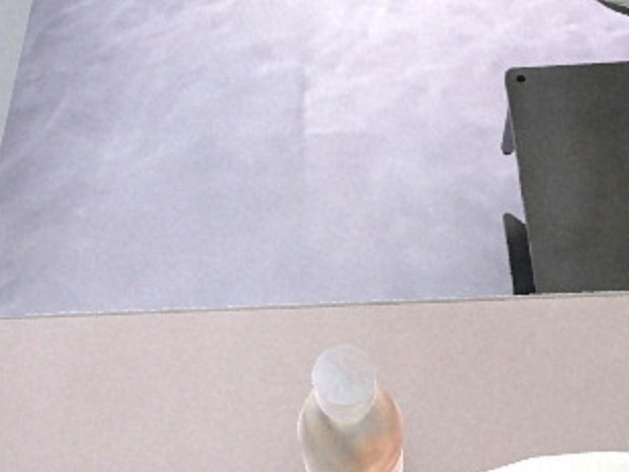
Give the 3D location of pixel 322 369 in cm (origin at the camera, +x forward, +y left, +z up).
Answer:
(33.0, -0.3, -4.7)

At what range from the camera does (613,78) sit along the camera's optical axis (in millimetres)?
1202

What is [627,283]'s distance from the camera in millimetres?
1056

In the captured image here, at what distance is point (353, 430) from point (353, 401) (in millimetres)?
30

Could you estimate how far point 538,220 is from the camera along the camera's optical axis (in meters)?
1.105

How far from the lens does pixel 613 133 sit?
115.9cm

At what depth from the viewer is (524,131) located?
46.08 inches

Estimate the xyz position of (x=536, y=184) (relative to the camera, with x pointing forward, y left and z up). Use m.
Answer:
(1.131, -0.267, 0.062)

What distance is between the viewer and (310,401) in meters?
0.363

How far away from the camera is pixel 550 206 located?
1114 mm

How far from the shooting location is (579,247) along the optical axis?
1.084 meters
